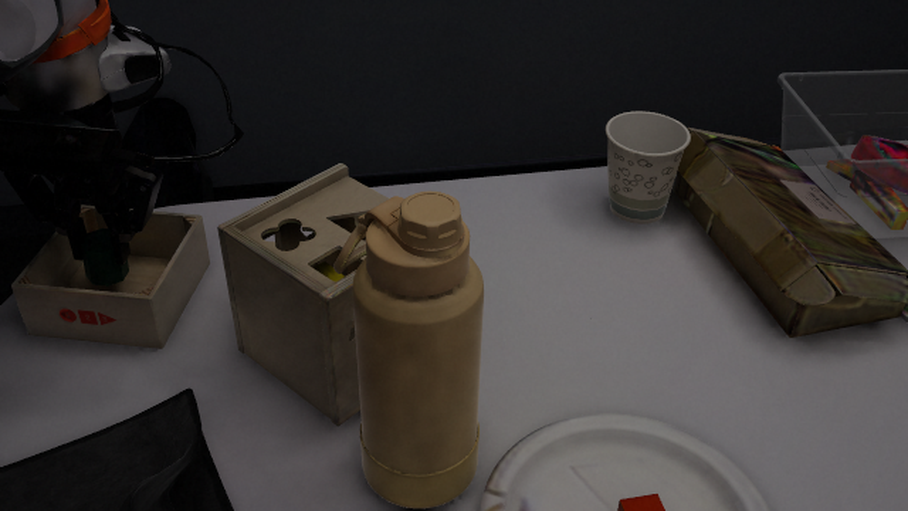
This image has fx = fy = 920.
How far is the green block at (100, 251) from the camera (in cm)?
87.2
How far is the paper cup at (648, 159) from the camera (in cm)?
101.1
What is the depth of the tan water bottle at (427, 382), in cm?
65.9
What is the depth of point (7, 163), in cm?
69.7
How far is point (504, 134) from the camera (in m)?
2.294
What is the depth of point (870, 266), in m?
0.858
